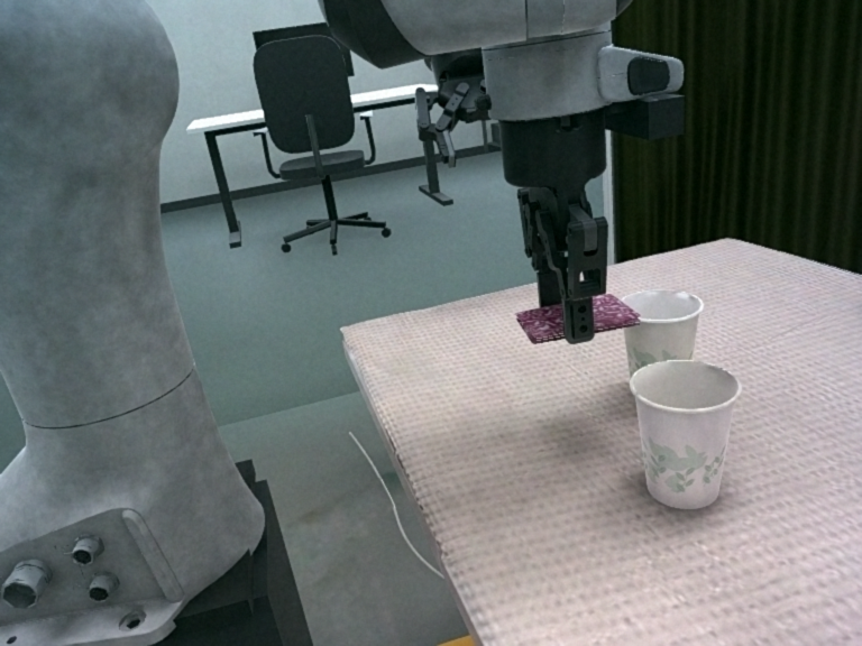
Judging from the image, the paper cup located at 694,442 is about 105 mm long.
The paper cup located at 694,442 lies at roughly 438 mm from the camera.
